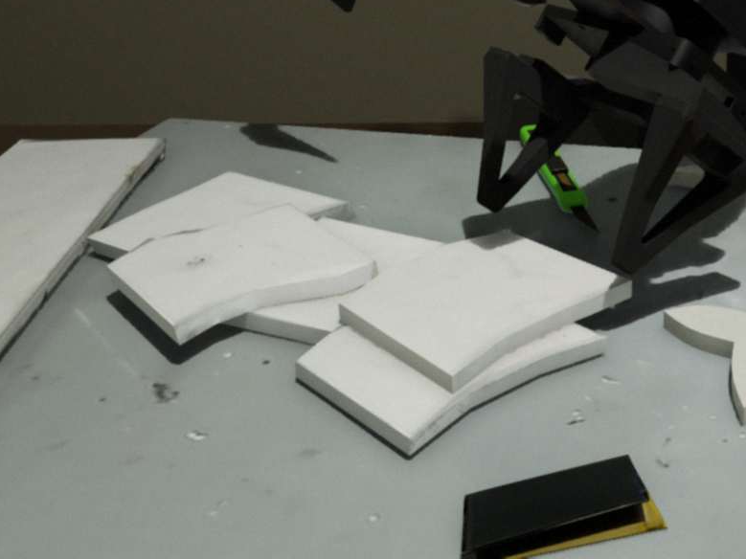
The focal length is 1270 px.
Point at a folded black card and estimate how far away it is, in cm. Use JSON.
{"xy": [491, 515], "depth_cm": 46.4}
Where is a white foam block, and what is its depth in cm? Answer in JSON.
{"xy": [461, 306], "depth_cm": 58.0}
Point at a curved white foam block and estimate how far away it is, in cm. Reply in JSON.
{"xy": [401, 392], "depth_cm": 53.4}
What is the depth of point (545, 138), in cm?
66.2
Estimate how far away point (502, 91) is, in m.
0.63
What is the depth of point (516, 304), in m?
0.58
